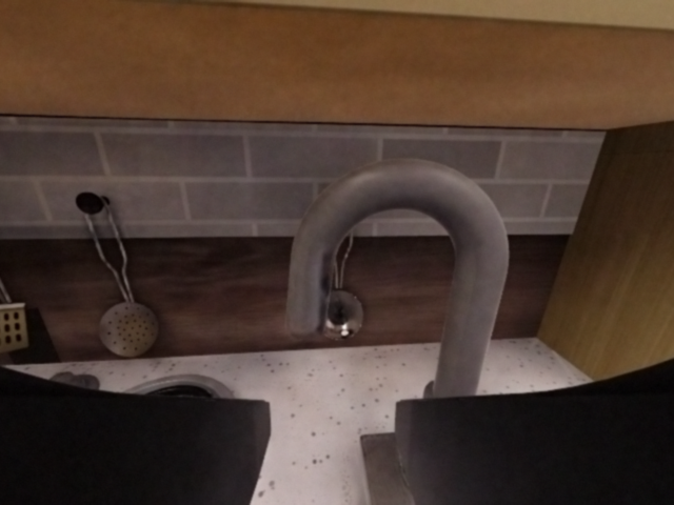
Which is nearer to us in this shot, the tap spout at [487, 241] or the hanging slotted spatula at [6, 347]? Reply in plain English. Of the hanging slotted spatula at [6, 347] and the tap spout at [487, 241], the one nearer the lens is the tap spout.
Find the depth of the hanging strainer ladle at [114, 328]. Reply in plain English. The distance between the lens and the hanging strainer ladle at [114, 328] is 23.4 cm.
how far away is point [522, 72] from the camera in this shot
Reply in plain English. Seen from the camera, point [522, 72] lies at a depth of 9.9 cm.
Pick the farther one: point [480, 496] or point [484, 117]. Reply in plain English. Comparing how far point [480, 496] and point [484, 117] are from the camera, the farther is point [484, 117].
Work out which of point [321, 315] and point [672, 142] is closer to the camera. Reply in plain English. Between point [321, 315] and point [672, 142], the one that comes first in depth is point [321, 315].
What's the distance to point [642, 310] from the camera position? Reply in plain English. The range from the camera to point [642, 310] is 20.8 cm.
